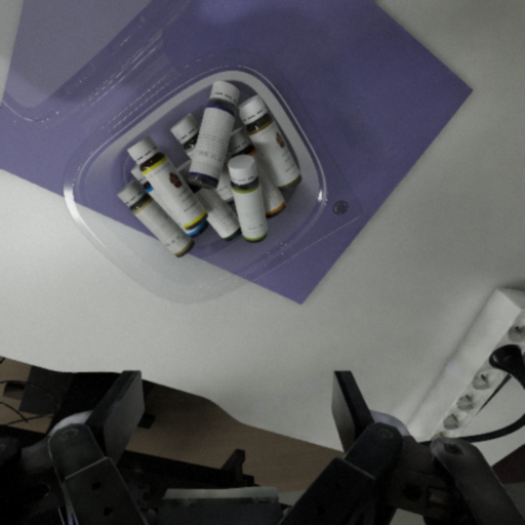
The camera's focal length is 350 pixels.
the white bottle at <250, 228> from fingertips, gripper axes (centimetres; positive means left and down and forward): -0.1, -5.0, +15.0
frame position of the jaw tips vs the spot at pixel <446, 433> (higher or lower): higher
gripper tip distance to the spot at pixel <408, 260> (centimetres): 28.5
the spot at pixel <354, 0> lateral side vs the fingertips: right
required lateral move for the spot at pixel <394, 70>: right
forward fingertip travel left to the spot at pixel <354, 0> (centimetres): 14.6
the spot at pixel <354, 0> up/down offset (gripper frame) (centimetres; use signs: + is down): -22.0
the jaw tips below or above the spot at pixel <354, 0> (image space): below
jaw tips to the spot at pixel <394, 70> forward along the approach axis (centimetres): 16.3
